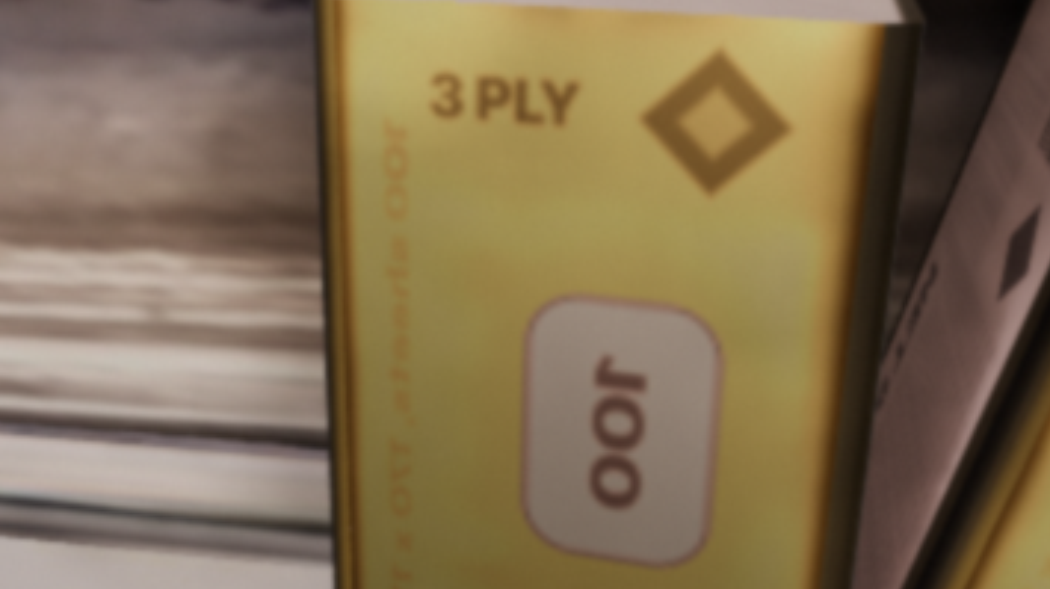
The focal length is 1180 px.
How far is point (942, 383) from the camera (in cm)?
16.4
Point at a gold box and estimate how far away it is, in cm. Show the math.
Pixel: (705, 208)
Edge pixels: (326, 340), (884, 340)
Size in the image = 884 - 326 = 558 px
Actual size ~ 6.8 cm
Distance from the camera = focal length * actual size / size in the image = 1180 * 6.8 / 558 = 14.4 cm
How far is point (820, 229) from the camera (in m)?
0.131
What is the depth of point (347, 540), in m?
0.161
